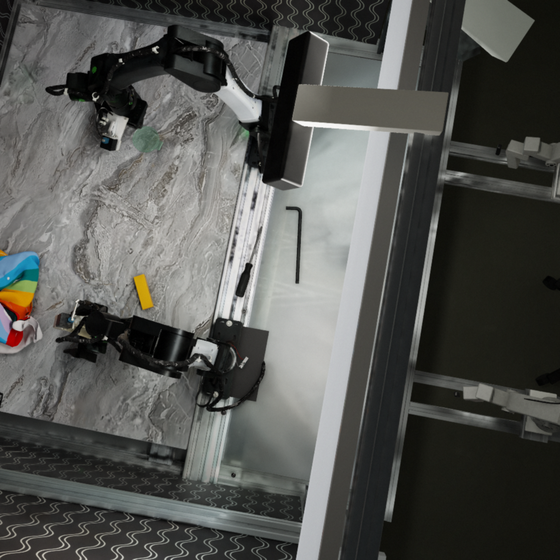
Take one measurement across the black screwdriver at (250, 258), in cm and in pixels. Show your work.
Actual size ~ 19.3 cm
Edge pixels: (238, 296), (262, 226)
Size in pixels = sqrt((262 - 238)**2 + (296 - 226)**2) = 74 px
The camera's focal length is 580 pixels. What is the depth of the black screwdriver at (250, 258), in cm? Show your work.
Depth = focal length * actual size / size in pixels = 580 * 19.3 / 74 = 151.3 cm
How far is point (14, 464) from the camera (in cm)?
128.8
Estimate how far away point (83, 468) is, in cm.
135.3
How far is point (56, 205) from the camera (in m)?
1.55
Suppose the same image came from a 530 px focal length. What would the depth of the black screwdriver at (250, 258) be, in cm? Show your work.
Depth = focal length * actual size / size in pixels = 530 * 19.3 / 74 = 138.2 cm
